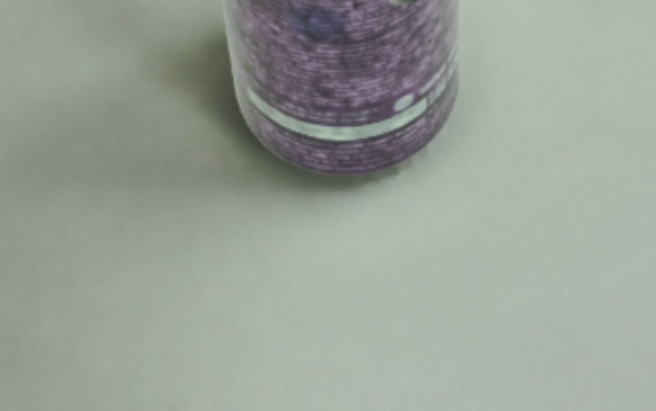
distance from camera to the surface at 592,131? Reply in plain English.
The distance from the camera to the surface at 592,131 is 70.2 cm.
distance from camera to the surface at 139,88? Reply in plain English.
The depth of the surface at 139,88 is 71.3 cm.
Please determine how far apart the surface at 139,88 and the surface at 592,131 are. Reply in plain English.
The segment joining the surface at 139,88 and the surface at 592,131 has a length of 11.5 cm.
